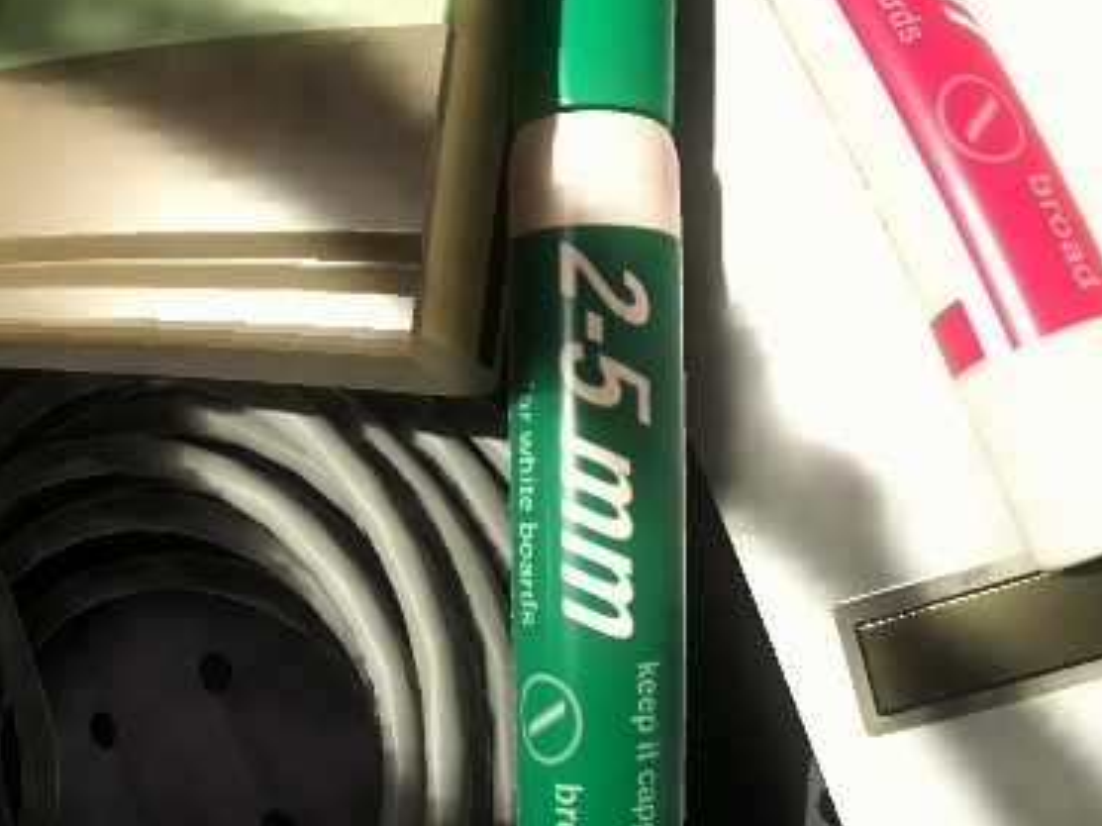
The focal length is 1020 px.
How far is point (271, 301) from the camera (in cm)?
8.3
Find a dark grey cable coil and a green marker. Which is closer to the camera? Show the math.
Dark grey cable coil: at (81, 432), depth ≈ 13.9 cm
Green marker: at (619, 280), depth ≈ 9.1 cm
Compare the depths: 9.1 < 13.9
Closer to the camera: green marker
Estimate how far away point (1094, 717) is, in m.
0.09
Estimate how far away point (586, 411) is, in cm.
9.1
